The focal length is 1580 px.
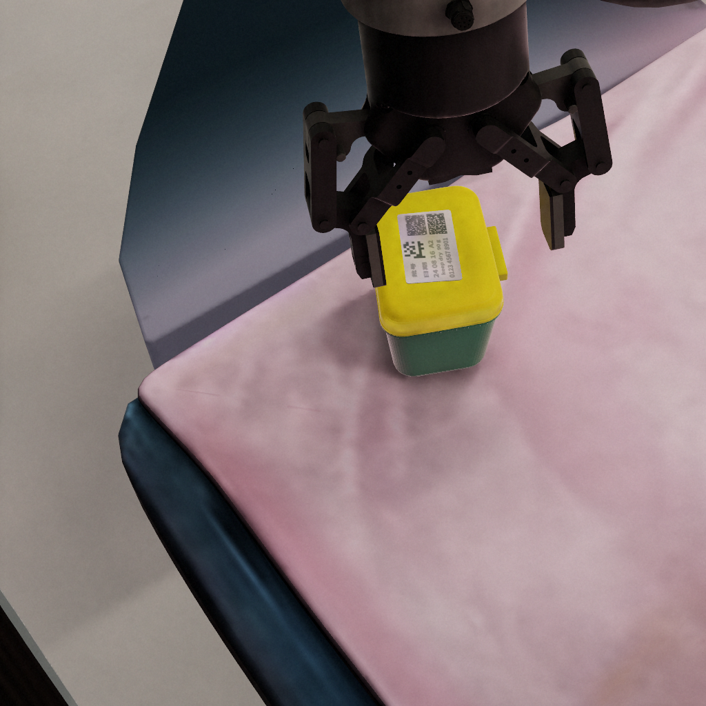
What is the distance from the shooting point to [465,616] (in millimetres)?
824

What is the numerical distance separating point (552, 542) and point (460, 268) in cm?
15.6

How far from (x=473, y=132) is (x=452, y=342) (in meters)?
0.162

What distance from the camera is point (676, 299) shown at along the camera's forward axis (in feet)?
3.021

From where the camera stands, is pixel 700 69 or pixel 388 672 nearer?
pixel 388 672

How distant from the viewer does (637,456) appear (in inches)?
34.27

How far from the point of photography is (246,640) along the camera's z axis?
2.739ft

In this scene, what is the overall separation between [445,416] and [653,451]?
117 mm

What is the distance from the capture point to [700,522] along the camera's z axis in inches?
33.38

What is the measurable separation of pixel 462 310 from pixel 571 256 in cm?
13.0

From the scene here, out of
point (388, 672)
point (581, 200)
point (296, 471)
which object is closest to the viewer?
point (388, 672)

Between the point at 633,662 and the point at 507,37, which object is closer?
the point at 507,37

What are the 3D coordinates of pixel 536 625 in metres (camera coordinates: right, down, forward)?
(0.096, 0.142, 0.822)

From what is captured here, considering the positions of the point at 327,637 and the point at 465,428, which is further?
the point at 465,428

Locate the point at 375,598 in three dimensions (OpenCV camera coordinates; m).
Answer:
(0.012, 0.129, 0.829)

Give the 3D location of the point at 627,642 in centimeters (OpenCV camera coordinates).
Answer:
(14.2, 15.0, 81.7)

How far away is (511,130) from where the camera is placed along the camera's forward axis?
2.421 feet

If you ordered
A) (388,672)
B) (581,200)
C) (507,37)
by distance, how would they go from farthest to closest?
(581,200) → (388,672) → (507,37)

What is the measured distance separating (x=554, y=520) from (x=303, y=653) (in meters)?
0.153

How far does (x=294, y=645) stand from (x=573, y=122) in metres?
0.307

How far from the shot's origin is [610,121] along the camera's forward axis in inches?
39.01

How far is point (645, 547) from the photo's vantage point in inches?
33.19

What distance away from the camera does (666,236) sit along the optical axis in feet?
3.097
